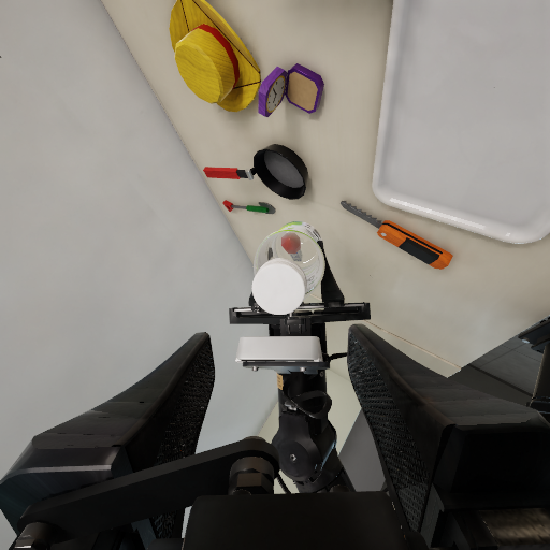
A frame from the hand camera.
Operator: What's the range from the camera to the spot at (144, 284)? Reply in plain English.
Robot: Around 67.4 cm.
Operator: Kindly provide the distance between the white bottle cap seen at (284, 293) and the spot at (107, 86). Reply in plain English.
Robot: roughly 48.5 cm
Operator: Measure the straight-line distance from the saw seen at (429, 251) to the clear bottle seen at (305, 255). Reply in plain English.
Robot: 27.7 cm or so.
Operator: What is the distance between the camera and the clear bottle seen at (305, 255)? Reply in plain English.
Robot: The clear bottle seen at (305, 255) sits about 24.1 cm away.
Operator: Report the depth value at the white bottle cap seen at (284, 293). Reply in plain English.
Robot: It's roughly 20.7 cm from the lens.
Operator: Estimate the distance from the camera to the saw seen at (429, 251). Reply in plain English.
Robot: 42.7 cm, roughly.
